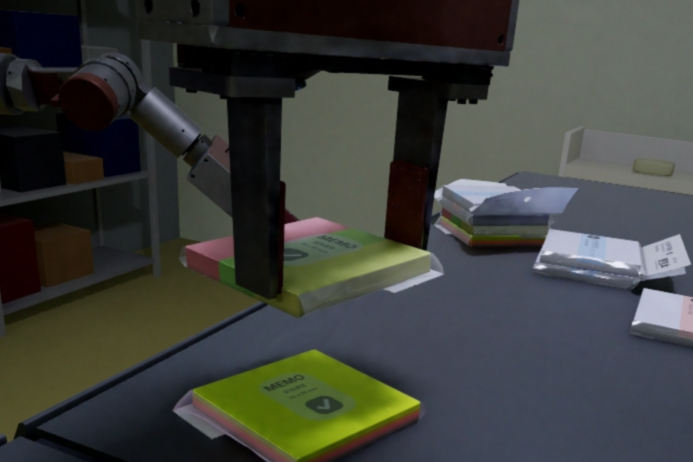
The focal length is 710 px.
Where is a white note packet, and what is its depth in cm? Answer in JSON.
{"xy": [622, 260], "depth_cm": 56.0}
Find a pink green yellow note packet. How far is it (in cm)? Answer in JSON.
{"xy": [322, 283], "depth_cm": 27.5}
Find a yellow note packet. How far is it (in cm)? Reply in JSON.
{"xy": [293, 409], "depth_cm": 32.5}
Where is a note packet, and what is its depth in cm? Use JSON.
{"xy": [498, 220], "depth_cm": 64.2}
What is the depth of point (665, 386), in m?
0.403
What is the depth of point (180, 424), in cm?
32.6
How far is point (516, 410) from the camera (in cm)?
36.3
